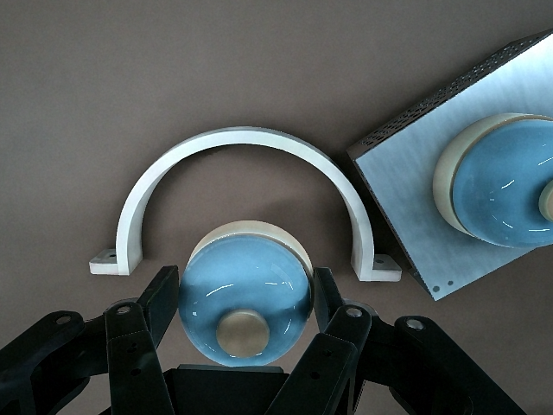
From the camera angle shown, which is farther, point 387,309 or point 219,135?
point 387,309

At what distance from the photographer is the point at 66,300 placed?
8.95 inches

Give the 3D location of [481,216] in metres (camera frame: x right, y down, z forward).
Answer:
(0.092, 0.004, 0.149)

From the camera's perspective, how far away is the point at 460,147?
0.158m

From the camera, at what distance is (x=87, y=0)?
6.92 inches

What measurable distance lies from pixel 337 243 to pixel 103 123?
17.4 centimetres

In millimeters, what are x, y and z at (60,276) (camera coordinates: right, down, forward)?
(-159, 50, 222)

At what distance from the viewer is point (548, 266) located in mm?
233

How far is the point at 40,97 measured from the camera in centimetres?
18.8

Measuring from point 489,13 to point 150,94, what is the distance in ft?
0.665

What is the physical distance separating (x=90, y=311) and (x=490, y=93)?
28.8cm

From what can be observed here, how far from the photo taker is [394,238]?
22.3cm

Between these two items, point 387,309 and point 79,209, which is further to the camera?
point 387,309

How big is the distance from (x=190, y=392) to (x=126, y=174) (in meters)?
0.163

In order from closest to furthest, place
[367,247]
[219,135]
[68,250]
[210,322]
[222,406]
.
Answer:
1. [222,406]
2. [210,322]
3. [219,135]
4. [367,247]
5. [68,250]

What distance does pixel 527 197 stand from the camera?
0.452 ft

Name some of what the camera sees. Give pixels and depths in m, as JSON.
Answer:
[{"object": "blue bell", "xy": [274, 296], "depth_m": 0.124}]

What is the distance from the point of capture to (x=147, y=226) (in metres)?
0.214
